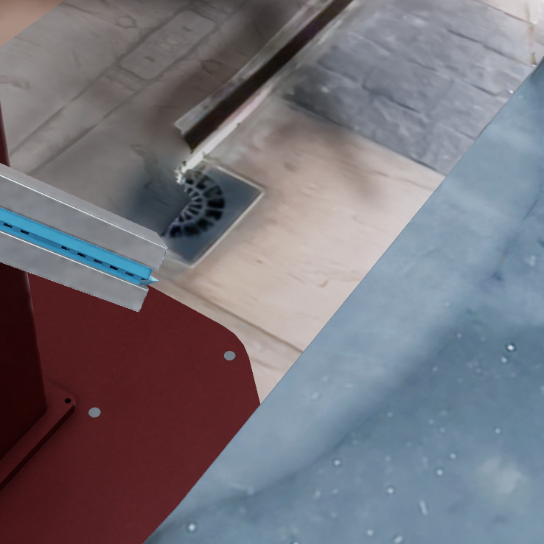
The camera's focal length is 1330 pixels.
Measured from the camera, the closer of the point at (x=518, y=113) and the point at (x=118, y=83) is the point at (x=518, y=113).
The image puts the point at (x=298, y=79) at a depth of 2.18m.
Seen from the camera, of the point at (x=105, y=107) and the point at (x=130, y=232) the further one is the point at (x=105, y=107).
The z-distance from the camera to the point at (x=158, y=304) is 1.45m.
